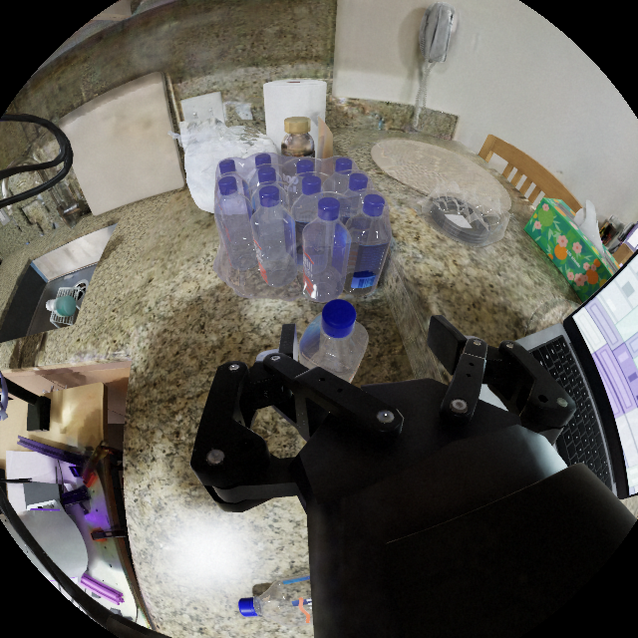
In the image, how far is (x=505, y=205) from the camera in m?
0.453

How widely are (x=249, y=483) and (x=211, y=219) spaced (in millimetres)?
621

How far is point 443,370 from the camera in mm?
274

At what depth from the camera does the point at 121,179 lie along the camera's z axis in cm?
55.3

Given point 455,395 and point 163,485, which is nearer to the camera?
point 455,395

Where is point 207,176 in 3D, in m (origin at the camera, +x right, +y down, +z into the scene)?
(-0.230, -0.294, 0.448)

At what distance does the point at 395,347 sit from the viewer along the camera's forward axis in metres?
0.398

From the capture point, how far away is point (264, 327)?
1.345 ft

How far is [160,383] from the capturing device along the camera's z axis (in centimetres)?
35.0

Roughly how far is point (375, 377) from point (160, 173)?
0.789 meters

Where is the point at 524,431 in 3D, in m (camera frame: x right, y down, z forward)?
(0.046, 0.025, 0.041)

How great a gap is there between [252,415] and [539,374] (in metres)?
0.132

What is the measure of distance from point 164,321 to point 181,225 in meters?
0.281

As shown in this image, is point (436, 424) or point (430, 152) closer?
point (436, 424)

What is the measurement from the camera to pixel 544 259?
37.4 centimetres

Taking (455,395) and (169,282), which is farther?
(169,282)

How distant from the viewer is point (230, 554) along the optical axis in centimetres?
22.7

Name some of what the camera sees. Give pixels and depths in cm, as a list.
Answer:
- water bottles (355, 283): 41.0 cm
- cutting board (130, 150): 49.4 cm
- green tissue box (586, 271): 29.6 cm
